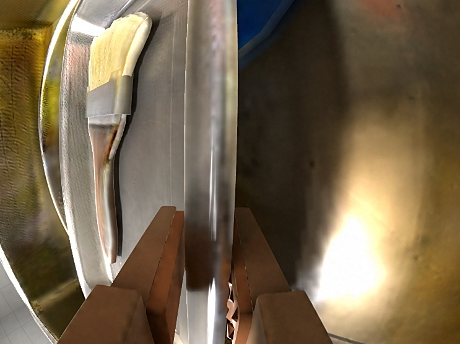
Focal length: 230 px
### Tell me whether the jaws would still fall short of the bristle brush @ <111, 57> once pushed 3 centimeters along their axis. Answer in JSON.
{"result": true}

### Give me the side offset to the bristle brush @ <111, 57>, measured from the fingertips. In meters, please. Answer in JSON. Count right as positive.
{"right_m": -0.059}

